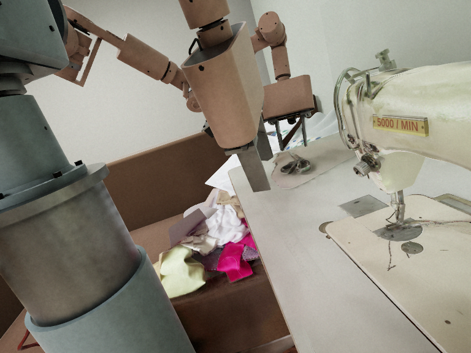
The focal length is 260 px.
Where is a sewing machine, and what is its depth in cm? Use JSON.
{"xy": [403, 246], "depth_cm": 35.3}
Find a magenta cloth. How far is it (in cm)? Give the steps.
Location: (237, 252)
Endpoints: (217, 265), (244, 260)
Span in the image = √((244 − 217)² + (265 − 260)²) = 27 px
True span ≈ 10.9 cm
Distance from the camera = focal length × true span ÷ span in the image = 260 × 10.9 ÷ 27 = 105.0 cm
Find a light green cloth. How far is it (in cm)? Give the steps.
Location: (191, 271)
Endpoints: (160, 276), (199, 261)
Span in the image = √((199 − 160)² + (276 − 261)²) = 42 px
True span ≈ 16.1 cm
Distance from the camera = focal length × true span ÷ span in the image = 260 × 16.1 ÷ 42 = 99.7 cm
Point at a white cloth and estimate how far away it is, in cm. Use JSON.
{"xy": [217, 226], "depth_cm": 119.0}
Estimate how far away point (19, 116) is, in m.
0.308
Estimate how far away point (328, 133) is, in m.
1.191
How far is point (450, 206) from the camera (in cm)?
39.9
